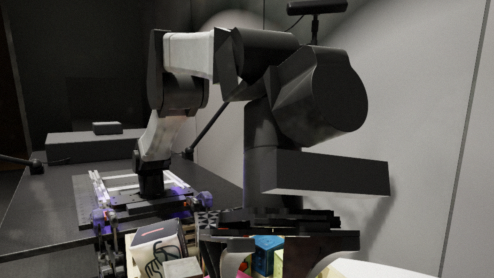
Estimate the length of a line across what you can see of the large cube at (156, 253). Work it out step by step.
Actual size ≈ 9.2 cm
Edges: (134, 260), (186, 246)
Apparent size = sqrt((186 - 134)^2 + (260 - 246)^2) = 54 px
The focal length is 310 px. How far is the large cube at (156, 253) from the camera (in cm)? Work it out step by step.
Depth = focal length * actual size / apparent size = 310 * 9.2 / 54 = 52.8 cm
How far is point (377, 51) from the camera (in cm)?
126.4
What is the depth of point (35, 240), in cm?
60.8
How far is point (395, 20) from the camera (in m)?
1.181
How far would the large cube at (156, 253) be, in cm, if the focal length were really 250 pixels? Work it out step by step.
Depth = focal length * actual size / apparent size = 250 * 9.2 / 54 = 42.6 cm
